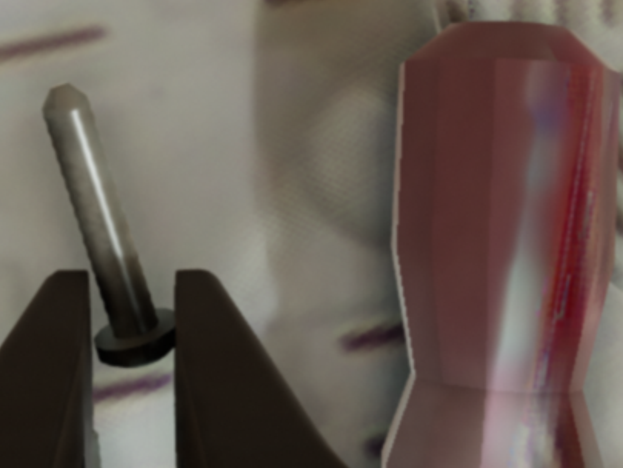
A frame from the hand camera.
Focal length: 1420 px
Operator: What move in the gripper's own frame would carry the fingertips to the screwdriver? (in centimetres)
Robot: Right 3.4 cm, up 0.5 cm, forward 1.4 cm
